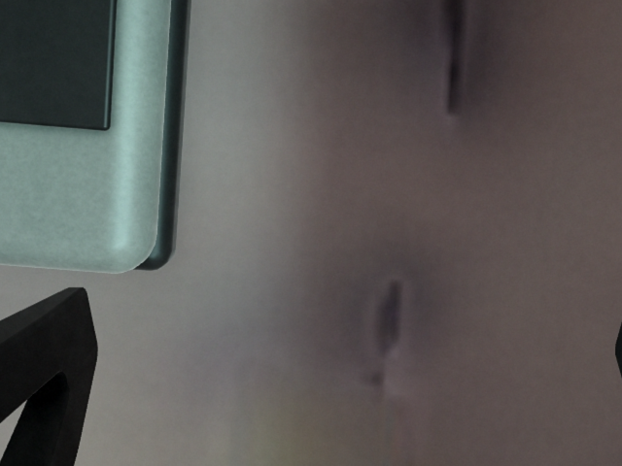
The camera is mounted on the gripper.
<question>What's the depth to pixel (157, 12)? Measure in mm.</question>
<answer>666mm</answer>
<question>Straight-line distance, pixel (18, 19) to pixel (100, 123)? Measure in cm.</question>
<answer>11.4cm</answer>
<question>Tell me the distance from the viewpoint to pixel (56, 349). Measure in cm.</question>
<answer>10.5cm</answer>
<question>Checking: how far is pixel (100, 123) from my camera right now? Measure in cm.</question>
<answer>64.8cm</answer>
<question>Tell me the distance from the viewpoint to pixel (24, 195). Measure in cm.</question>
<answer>66.1cm</answer>
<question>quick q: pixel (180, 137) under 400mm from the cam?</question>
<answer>no</answer>
